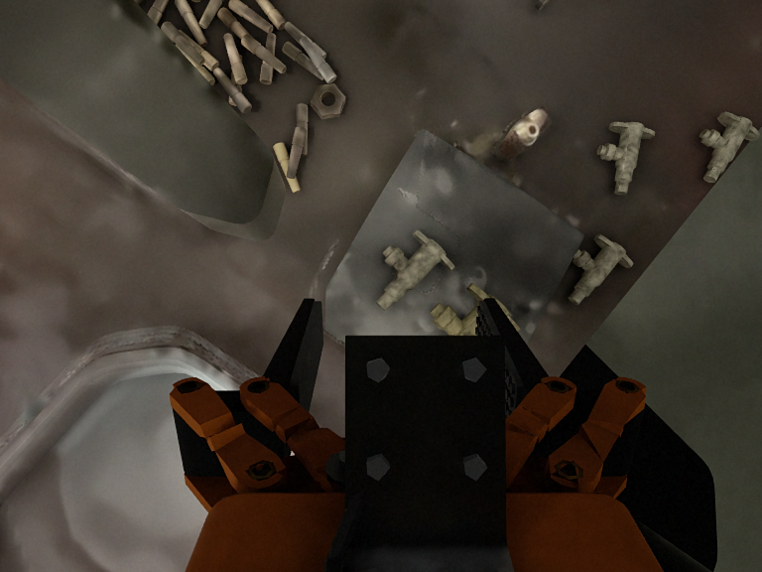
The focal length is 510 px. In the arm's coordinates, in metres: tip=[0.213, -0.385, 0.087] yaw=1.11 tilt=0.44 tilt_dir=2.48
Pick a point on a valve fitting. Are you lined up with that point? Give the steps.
Valve fitting: at (632, 129)
Where the gripper would land: (379, 313)
Error right in the image ≈ 0.181 m
Error up in the image ≈ 0.129 m
Image right, in the arm's axes = (cos(yaw), sin(yaw)) = (cos(1.11), sin(1.11)) = (0.445, 0.896)
Image up, in the arm's axes = (-sin(yaw), cos(yaw)) = (-0.896, 0.445)
Move = error right * image right + error up * image up = 0.181 * (0.445, 0.896) + 0.129 * (-0.896, 0.445) = (-0.035, 0.220) m
Target = tip + move = (0.213, -0.385) + (-0.035, 0.220) = (0.178, -0.165) m
Length of the move = sqrt((-0.035)^2 + 0.220^2) = 0.223 m
Lined up (within 0.02 m)? 0.223 >= 0.02, so no
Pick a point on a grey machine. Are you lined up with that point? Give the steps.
Grey machine: at (226, 181)
Where the gripper would land: (379, 313)
Error right in the image ≈ -0.086 m
Error up in the image ≈ 0.071 m
Image right, in the arm's axes = (cos(yaw), sin(yaw)) = (cos(1.11), sin(1.11)) = (0.445, 0.896)
Image up, in the arm's axes = (-sin(yaw), cos(yaw)) = (-0.896, 0.445)
Move = error right * image right + error up * image up = -0.086 * (0.445, 0.896) + 0.071 * (-0.896, 0.445) = (-0.102, -0.045) m
Target = tip + move = (0.213, -0.385) + (-0.102, -0.045) = (0.111, -0.430) m
Length of the move = sqrt((-0.102)^2 + (-0.045)^2) = 0.111 m
Lined up (within 0.02 m)? 0.111 >= 0.02, so no
